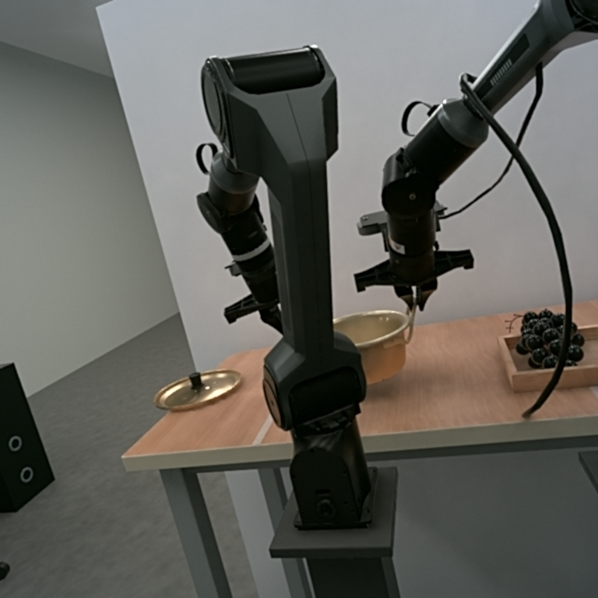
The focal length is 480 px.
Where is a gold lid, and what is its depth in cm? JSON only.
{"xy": [211, 389], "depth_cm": 88.7}
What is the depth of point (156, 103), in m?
1.028
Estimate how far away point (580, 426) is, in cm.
54.8
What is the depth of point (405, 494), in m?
1.117
